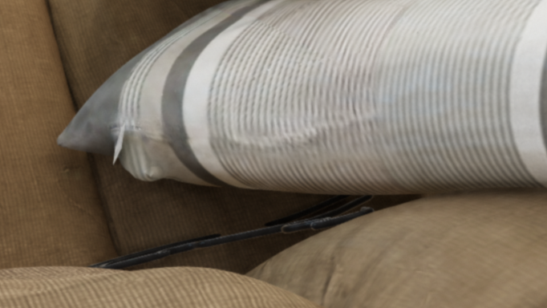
1. Looking at this photo, would you say the grey striped pillow located at (285,123) is nearer to the camera than pixel (434,289)?
no
2. Looking at this photo, would you say the black bent wire located at (320,224) is nearer to the camera than pixel (309,200)?
yes
3. Looking at this photo, would you say pixel (107,103) is nearer to the camera than pixel (458,123)?
no
4. Looking at this photo, would you say pixel (184,11) is nearer to the camera than pixel (163,112)?
no
5. depth from camera for pixel (242,154)
Roughly is fine. Write numbers in words.
ninety-six centimetres
6. How far is the grey striped pillow located at (285,123) to the black bent wire located at (320,224)? Roughly is fine. Write numbers in words.
nine centimetres
